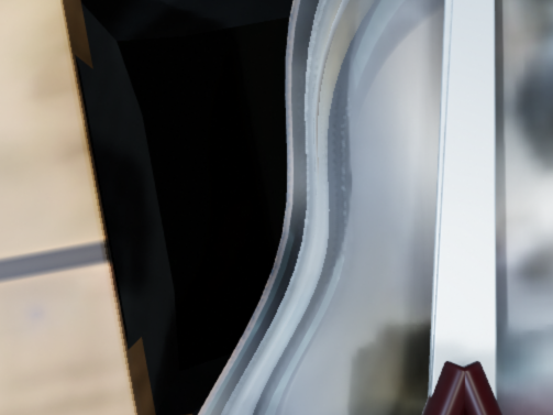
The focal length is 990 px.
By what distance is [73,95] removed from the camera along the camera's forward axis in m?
0.22

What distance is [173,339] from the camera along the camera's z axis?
325mm

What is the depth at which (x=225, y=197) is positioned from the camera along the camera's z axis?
0.34 metres

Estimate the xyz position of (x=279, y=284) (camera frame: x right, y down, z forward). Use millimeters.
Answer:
(1, 15, 188)

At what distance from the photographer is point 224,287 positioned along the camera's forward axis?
338 mm

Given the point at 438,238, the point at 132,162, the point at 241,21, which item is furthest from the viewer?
the point at 241,21

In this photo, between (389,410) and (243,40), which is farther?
(243,40)

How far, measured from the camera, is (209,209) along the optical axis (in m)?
0.34

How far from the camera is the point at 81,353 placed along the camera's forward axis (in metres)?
0.22

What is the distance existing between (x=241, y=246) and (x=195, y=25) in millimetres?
76

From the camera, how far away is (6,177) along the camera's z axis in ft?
0.73

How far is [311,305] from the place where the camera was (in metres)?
0.22

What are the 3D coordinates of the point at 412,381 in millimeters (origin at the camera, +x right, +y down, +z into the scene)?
(30, 39, 221)

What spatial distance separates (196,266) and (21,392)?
0.397 feet

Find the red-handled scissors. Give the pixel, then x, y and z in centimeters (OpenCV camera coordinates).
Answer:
(457, 366), at (3.6, 3.2, 19.8)

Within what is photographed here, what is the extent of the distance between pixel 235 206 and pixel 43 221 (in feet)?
0.40

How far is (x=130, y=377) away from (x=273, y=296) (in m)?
0.05

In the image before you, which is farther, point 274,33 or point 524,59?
point 274,33
